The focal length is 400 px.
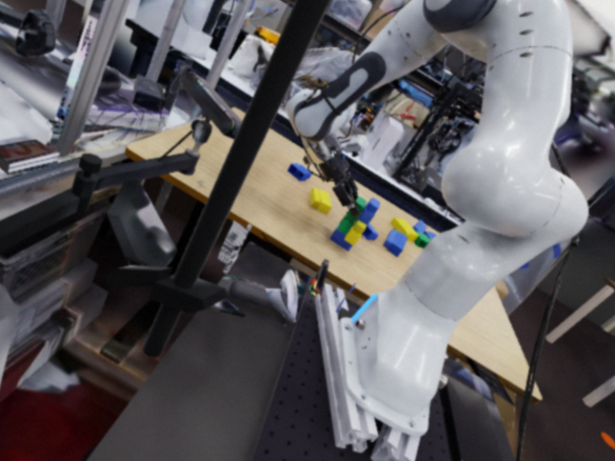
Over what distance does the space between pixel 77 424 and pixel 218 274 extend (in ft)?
3.050

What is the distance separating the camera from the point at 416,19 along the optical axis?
727mm

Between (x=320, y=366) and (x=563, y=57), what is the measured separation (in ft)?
1.870

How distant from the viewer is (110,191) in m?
1.247

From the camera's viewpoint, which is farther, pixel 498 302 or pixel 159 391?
pixel 498 302

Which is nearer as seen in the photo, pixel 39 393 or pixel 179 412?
pixel 179 412

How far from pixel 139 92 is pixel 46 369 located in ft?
2.958

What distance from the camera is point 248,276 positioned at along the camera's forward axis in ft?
2.548

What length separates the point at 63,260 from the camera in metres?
1.179

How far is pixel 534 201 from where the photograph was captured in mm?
486

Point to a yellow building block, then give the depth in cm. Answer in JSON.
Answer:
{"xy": [324, 202], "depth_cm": 123.2}

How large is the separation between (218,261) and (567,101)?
5.802 ft

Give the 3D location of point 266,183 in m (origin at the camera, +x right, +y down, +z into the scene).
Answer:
(-0.123, -0.142, 1.204)

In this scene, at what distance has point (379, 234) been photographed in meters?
1.342

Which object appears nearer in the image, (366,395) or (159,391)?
(159,391)

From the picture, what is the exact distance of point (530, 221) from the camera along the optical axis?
50.9 cm

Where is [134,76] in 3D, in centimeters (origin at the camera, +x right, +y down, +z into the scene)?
(-82.0, -73.0, 185.5)

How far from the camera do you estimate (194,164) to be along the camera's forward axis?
68.9cm
